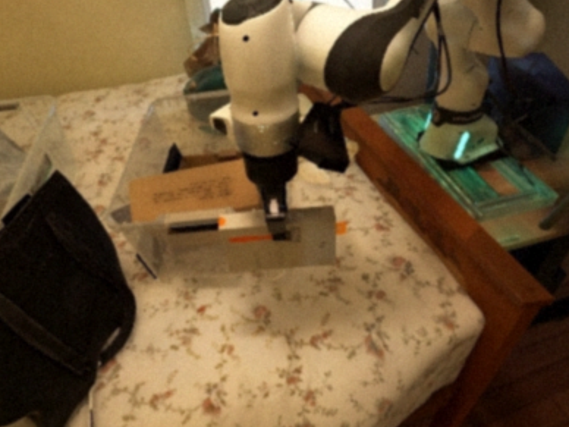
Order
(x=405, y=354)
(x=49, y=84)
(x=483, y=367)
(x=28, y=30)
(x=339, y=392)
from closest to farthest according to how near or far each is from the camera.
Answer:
(x=339, y=392)
(x=405, y=354)
(x=483, y=367)
(x=28, y=30)
(x=49, y=84)

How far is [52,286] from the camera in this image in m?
0.767

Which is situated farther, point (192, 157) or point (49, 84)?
point (49, 84)

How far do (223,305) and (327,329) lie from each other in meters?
0.246

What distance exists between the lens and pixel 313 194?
1.188 m

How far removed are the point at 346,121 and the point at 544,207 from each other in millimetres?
580

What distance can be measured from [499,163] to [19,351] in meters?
1.241

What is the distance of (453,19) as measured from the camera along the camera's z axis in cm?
92.9

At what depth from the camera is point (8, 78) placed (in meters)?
1.734

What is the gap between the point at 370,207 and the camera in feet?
3.774

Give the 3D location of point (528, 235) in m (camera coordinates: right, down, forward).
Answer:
(0.589, 0.052, 1.021)

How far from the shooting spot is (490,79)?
1.119 meters

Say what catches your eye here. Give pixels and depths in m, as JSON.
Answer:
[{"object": "long box", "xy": [250, 228], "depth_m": 0.635}]

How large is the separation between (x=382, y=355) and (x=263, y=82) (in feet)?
2.121

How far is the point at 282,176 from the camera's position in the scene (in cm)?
54.5

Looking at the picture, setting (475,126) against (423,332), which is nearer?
(423,332)

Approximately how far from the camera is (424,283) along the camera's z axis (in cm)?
96.3

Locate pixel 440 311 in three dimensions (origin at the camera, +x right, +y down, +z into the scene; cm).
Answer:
(34.1, 21.5, 91.8)
